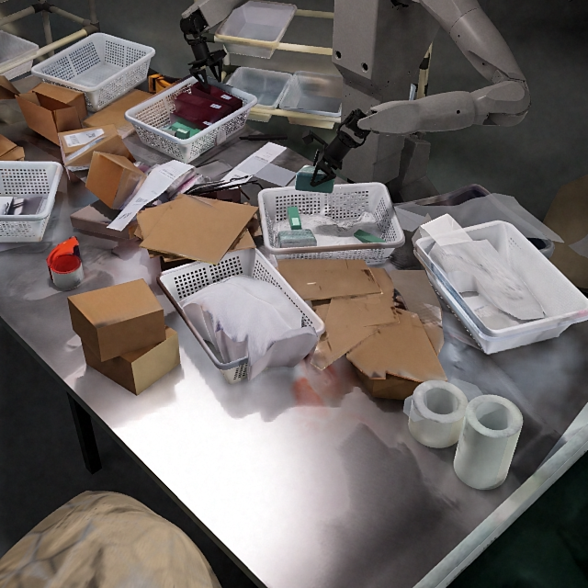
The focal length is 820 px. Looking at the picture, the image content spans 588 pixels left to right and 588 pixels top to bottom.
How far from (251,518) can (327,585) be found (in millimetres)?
224

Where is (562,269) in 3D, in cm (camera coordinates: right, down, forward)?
(112.0, -10.1, 340.5)

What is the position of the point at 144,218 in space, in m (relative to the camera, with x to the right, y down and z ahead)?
(-0.437, -0.222, 2.392)

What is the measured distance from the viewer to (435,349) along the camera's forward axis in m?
2.080

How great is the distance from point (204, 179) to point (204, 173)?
0.156 meters

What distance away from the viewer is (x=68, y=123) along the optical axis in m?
2.779

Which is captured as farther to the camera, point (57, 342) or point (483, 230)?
point (483, 230)

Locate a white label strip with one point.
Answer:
[152,188]

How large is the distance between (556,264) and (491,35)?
4.511ft

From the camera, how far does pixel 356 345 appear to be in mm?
2065

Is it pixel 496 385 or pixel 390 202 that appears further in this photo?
pixel 390 202

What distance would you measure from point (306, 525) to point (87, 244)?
3.831 ft

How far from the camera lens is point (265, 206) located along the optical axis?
8.261 ft

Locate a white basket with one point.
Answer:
(524, 258)

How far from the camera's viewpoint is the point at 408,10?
258.5cm

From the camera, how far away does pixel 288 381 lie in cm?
207.4

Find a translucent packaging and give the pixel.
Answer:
[467,261]

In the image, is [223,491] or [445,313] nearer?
[223,491]

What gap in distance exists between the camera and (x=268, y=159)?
2.842 meters

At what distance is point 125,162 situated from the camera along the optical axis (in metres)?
2.533
